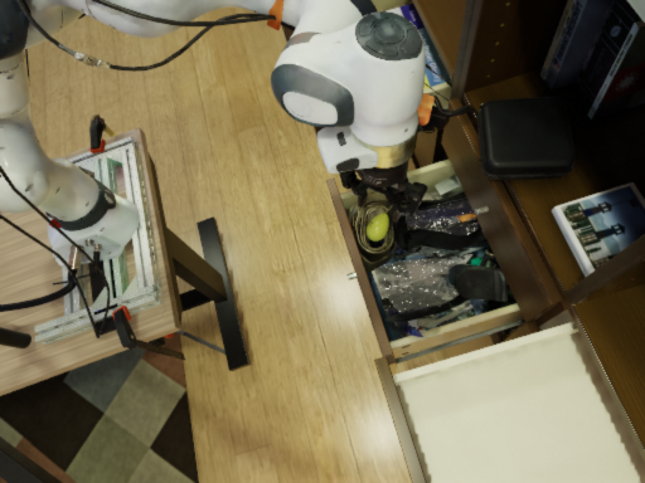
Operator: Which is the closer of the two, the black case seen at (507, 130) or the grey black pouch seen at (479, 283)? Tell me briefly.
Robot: Closer: the black case
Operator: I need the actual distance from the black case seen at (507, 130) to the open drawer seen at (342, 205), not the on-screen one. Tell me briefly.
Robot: Straight line: 30.5cm.
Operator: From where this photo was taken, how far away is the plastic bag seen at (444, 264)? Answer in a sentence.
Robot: It's roughly 80.7cm from the lens.
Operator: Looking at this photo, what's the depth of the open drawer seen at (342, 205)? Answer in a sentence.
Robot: The depth is 81.0cm.
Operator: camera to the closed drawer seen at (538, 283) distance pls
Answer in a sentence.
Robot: The closed drawer seen at (538, 283) sits about 59.9cm away.
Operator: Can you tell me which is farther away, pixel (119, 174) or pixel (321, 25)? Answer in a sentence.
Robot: Pixel (119, 174) lies farther out.
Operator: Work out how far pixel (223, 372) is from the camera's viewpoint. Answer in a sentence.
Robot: It's roughly 169.4cm from the lens.
